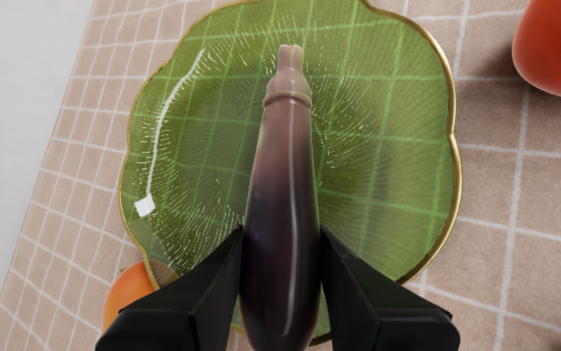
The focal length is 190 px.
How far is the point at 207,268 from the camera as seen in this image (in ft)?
0.243

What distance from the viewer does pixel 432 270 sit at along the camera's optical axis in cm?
12.5

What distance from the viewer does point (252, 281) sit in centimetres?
9.3

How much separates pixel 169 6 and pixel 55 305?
0.385 metres

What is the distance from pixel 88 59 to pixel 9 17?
84mm

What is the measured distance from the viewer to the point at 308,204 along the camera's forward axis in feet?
0.324

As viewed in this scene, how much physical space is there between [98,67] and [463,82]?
0.416m

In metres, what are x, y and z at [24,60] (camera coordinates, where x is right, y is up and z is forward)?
(-0.352, 0.159, 0.267)

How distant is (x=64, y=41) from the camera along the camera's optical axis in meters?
0.298

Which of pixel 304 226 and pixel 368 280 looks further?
pixel 304 226

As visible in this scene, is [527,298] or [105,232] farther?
[105,232]

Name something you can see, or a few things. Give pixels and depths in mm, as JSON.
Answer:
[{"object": "purple eggplant", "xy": [286, 206], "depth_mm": 95}]

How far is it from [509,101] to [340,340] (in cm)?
17.4

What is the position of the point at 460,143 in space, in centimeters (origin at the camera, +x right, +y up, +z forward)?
(12.0, 2.1, 12.9)

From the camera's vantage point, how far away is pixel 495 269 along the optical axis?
11.5cm

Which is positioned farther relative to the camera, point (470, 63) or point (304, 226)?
point (470, 63)

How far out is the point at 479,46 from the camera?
5.28 inches

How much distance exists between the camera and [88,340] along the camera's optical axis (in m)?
0.207
